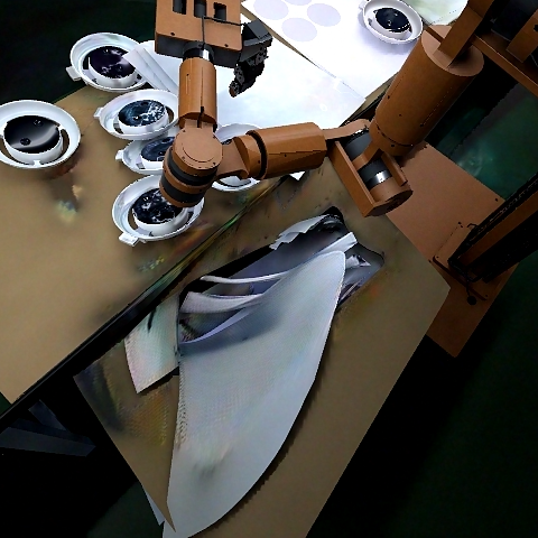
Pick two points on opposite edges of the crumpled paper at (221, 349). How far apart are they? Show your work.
Actual span ≈ 29.1 cm
Endpoints: (167, 298), (295, 419)
Apparent span = √((295 - 167)² + (419 - 298)²) = 176 px
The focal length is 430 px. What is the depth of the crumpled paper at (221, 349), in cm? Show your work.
Distance from the camera = focal length × actual span / apparent span = 430 × 29.1 / 176 = 71.1 cm
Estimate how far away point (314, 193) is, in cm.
85.4
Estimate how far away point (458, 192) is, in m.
1.386
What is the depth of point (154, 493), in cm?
62.7
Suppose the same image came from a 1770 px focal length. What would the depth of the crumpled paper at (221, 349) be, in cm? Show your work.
Distance from the camera = focal length × actual span / apparent span = 1770 × 29.1 / 176 = 292.7 cm
